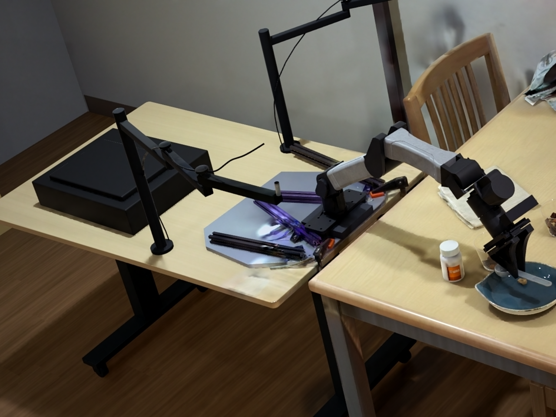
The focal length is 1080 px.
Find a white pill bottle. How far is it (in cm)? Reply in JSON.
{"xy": [455, 268], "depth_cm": 253.2}
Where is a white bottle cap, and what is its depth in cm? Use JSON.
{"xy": [452, 247], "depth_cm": 251.7}
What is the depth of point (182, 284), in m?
3.997
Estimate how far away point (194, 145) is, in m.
3.513
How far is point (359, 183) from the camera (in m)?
3.071
